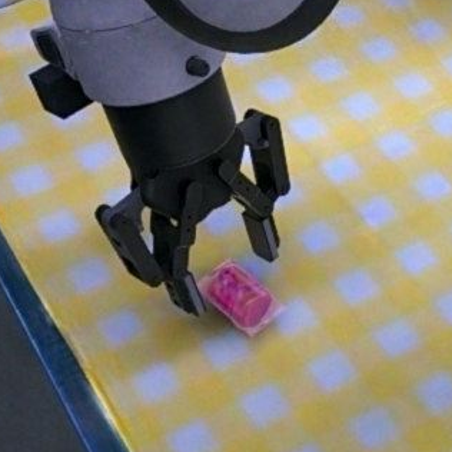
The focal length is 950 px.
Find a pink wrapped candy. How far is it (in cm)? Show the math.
Position in the image: (233, 299)
Opposite edges: (224, 313), (255, 280)
Apparent size = √((255 - 224)² + (313 - 280)²) = 45 px
Physical size ≈ 3.2 cm
Depth = focal length × physical size / apparent size = 950 × 3.2 / 45 = 67.6 cm
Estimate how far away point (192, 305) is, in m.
0.650
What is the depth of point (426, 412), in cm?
65.9
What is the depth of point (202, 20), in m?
0.412
